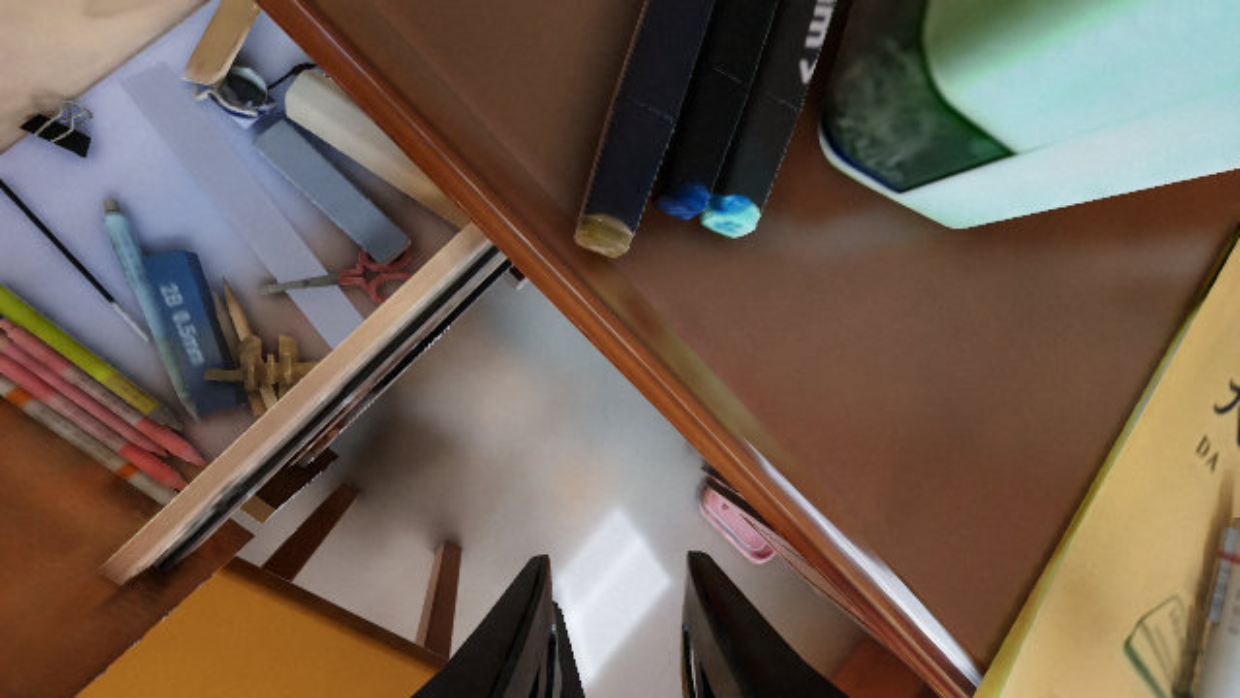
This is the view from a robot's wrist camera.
Question: I'm curious how long the blue flat box at pixel 188,287 is. Report lengths in cm. Number only.
Answer: 10.2

Question: Let me know the depth of the pink pen at pixel 66,386. Report lengths in cm. Number only.
Answer: 28.2

Question: How far does the blue flat box at pixel 188,287 lie from the point of view of this shot, in cm? Number only.
Answer: 29.1

Question: Tell me the distance from the viewpoint to the ruler at pixel 254,214. Report lengths in cm. Number only.
Answer: 30.9

